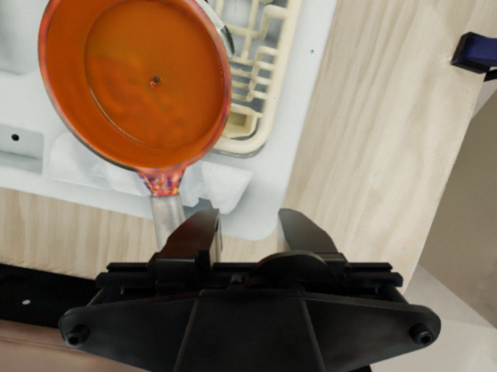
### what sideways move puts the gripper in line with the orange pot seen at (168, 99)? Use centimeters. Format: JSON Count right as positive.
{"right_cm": -4.8}

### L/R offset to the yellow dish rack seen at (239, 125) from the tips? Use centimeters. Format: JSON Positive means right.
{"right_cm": -0.9}

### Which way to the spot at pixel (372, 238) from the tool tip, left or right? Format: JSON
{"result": "right"}

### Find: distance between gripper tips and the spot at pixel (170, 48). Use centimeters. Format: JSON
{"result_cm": 10.8}

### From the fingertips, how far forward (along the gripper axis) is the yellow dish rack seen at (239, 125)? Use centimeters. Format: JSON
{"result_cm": 8.7}

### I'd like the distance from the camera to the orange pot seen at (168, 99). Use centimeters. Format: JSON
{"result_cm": 15.7}

